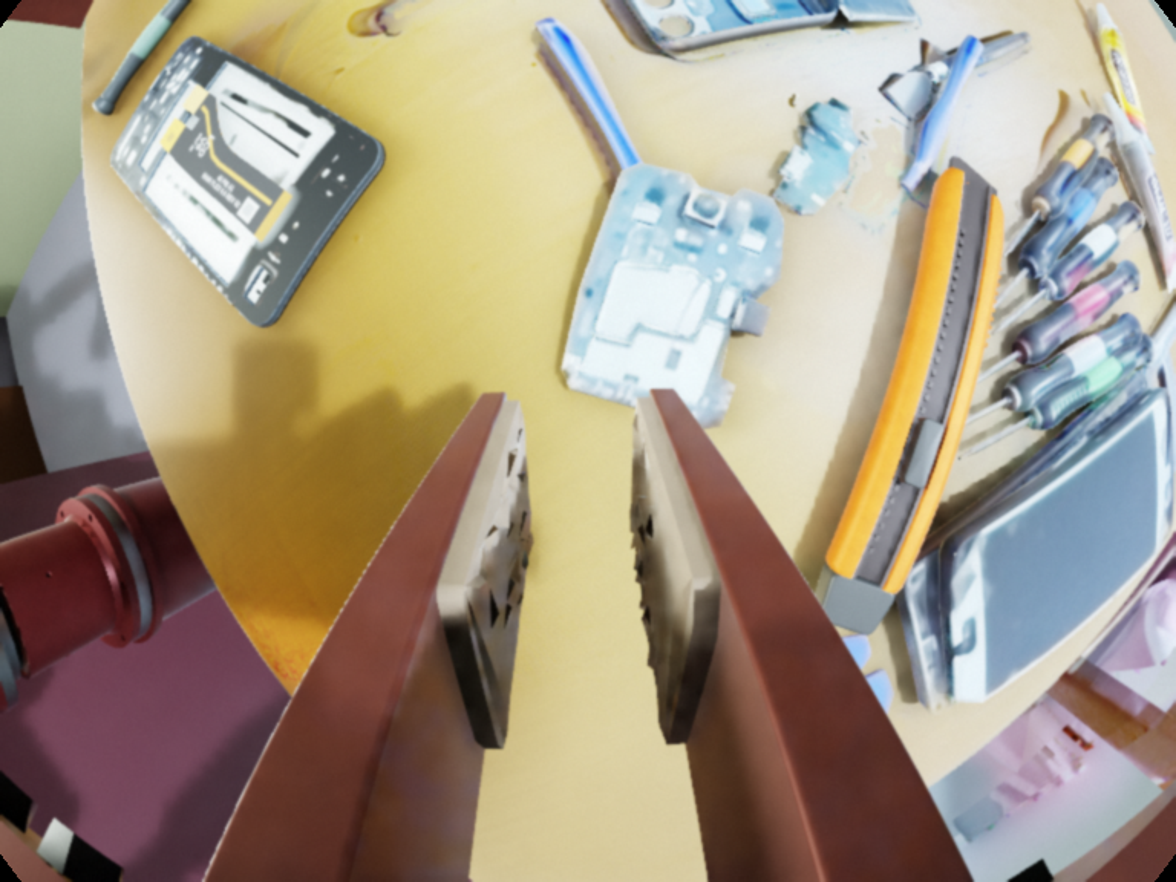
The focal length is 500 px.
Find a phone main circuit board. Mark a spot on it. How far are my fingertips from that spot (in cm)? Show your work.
Where the fingertips would meet: at (579, 468), depth ≈ 7.2 cm
Phone main circuit board: at (643, 282), depth ≈ 12.9 cm
Forward = object depth − fingertip depth = 12.9 − 7.2 = 5.7 cm
Right of the fingertips ≈ 1.6 cm
Down from the fingertips ≈ -4.7 cm
Distance = √(forward² + right² + down²) = √(5.7² + 1.6² + (-4.7)²) = 7.6 cm
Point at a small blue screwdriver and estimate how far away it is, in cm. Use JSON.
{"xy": [1031, 254], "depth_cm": 11.8}
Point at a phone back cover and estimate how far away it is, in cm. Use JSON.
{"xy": [720, 23], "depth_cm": 12.1}
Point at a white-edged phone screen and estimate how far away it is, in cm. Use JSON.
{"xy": [1107, 509], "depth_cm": 11.6}
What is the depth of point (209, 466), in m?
0.152
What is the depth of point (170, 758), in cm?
43.1
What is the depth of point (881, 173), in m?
0.128
